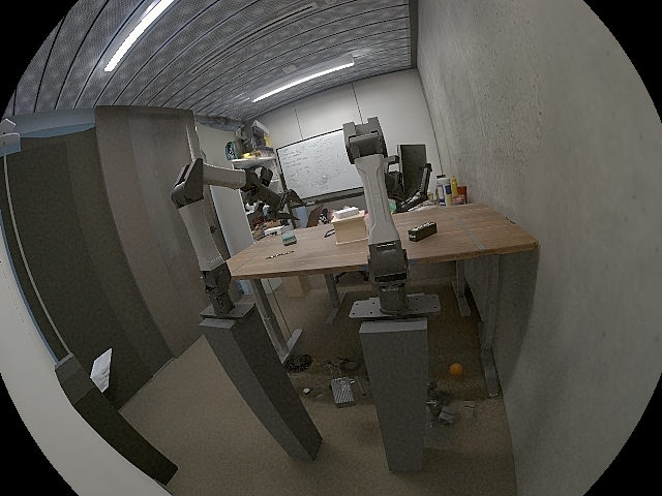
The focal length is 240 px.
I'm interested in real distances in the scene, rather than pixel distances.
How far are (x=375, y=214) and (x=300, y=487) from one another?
1197 mm

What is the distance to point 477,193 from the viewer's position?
135.1 centimetres

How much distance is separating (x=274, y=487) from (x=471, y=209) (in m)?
1.731

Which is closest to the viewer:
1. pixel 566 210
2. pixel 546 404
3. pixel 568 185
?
pixel 568 185

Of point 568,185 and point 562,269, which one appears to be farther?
point 562,269

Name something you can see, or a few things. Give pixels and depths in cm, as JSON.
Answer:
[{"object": "black box", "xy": [428, 228], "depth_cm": 91.3}, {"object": "wooden box", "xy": [344, 236], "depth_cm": 108.1}]

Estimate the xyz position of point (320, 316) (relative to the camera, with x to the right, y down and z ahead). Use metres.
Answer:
(-0.099, 0.627, 2.163)

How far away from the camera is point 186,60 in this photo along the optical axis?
1.293 m

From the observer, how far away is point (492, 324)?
3.698ft

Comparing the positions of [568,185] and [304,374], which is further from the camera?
[304,374]

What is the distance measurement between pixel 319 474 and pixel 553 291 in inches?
47.24

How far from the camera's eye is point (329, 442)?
3.121 ft

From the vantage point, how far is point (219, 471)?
0.792 meters

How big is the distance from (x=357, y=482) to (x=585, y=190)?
1301 mm

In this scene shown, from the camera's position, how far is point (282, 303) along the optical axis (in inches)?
101.54

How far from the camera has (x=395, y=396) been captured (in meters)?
0.525

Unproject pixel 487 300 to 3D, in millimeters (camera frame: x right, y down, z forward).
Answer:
(868, 289, 1138)

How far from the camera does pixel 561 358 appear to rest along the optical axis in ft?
1.418
